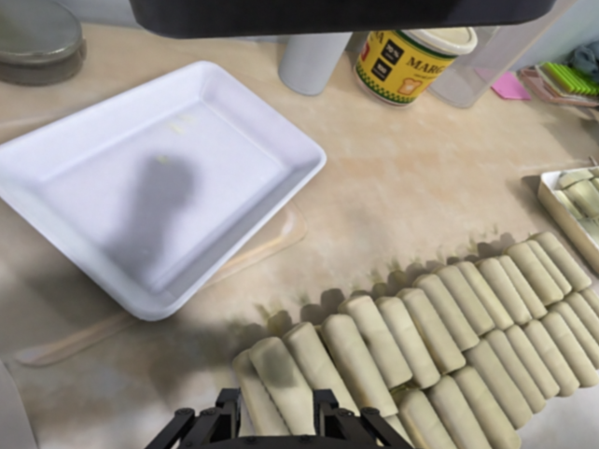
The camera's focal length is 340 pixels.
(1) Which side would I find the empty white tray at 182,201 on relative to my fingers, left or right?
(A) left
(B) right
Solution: A
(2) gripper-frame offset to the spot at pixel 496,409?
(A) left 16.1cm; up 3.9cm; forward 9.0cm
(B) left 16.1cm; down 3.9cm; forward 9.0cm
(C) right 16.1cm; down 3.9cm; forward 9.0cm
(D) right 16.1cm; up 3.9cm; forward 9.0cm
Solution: C
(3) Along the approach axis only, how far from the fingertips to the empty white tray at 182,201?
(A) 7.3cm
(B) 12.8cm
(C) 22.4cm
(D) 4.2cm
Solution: B
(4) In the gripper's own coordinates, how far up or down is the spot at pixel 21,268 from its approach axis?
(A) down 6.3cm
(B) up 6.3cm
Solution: B
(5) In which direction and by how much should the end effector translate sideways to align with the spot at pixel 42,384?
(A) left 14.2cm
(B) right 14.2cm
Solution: A
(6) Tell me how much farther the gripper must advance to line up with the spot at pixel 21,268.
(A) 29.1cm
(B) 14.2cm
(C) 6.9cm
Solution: C
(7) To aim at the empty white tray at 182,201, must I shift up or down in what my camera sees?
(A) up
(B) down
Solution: A
